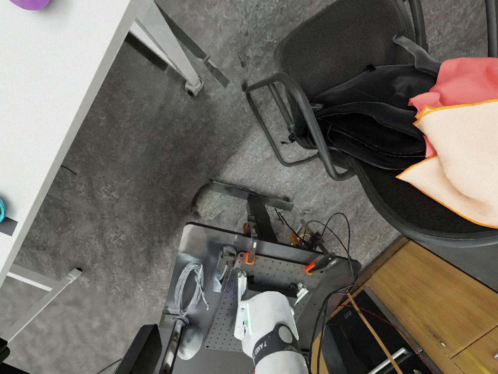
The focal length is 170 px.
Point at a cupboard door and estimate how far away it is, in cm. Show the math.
Pixel: (455, 297)
Edges: (414, 320), (463, 272)
Apparent size = √((463 - 414)² + (320 - 272)²) = 69 px
Physical size ≈ 45.0 cm
Distance from the camera = focal length × physical size / apparent size = 170 × 45.0 / 69 = 110.9 cm
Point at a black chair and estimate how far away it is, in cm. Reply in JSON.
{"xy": [320, 46], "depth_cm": 60.8}
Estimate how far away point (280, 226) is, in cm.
138.8
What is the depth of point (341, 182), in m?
1.310
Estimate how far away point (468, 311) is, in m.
1.011
